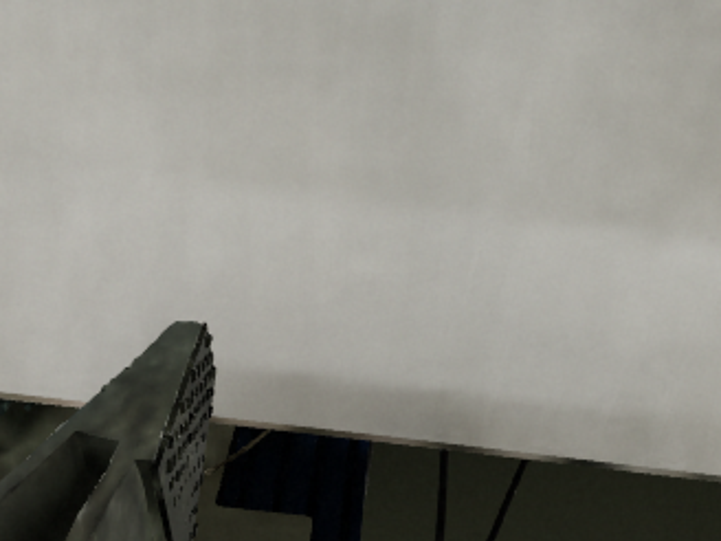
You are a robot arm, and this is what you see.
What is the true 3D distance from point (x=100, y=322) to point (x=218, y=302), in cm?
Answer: approximately 4.0 cm
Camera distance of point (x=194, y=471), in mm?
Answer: approximately 120 mm
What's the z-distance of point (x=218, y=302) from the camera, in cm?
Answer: approximately 34.0 cm
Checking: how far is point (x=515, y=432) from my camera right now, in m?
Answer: approximately 0.359 m
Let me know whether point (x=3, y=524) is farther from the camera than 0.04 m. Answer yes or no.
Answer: yes
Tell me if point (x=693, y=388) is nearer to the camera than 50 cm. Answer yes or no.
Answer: yes
